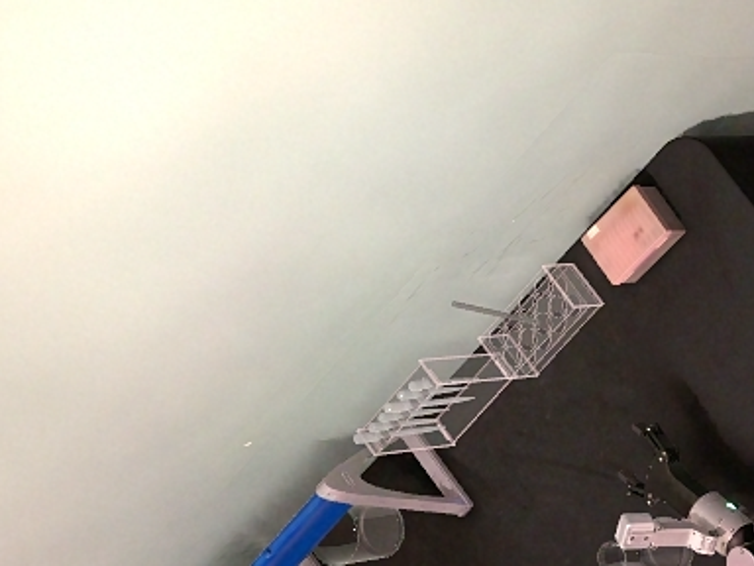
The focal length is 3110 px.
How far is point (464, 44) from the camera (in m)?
3.672
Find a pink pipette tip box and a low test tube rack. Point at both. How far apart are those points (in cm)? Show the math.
Pink pipette tip box: pixel (641, 217), depth ≈ 424.6 cm
Low test tube rack: pixel (576, 293), depth ≈ 432.0 cm
Gap in the image plane ≈ 13.6 cm
Depth gap = 432.0 - 424.6 = 7.4 cm
Total distance = √(gap in the image plane² + depth gap²) = √(13.6² + 7.4²) = 15.5 cm
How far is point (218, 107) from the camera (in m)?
3.436
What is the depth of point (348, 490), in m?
4.320
